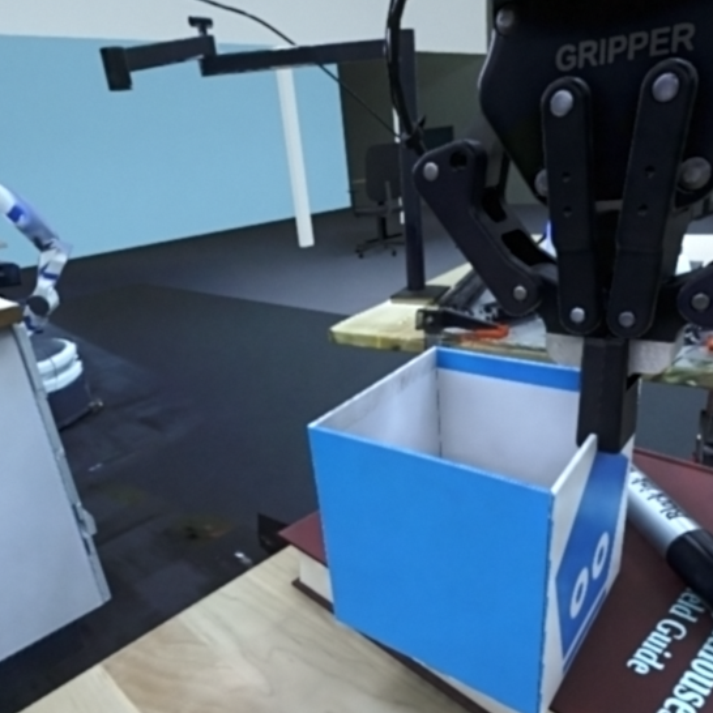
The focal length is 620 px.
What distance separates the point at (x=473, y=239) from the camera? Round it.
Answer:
about 20 cm
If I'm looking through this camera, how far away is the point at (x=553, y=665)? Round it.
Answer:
about 19 cm
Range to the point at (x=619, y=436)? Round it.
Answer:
about 19 cm
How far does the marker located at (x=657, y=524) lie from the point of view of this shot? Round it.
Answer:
about 26 cm
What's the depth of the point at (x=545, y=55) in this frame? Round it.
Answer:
about 17 cm
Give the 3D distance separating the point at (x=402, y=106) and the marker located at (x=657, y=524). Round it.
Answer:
about 24 cm
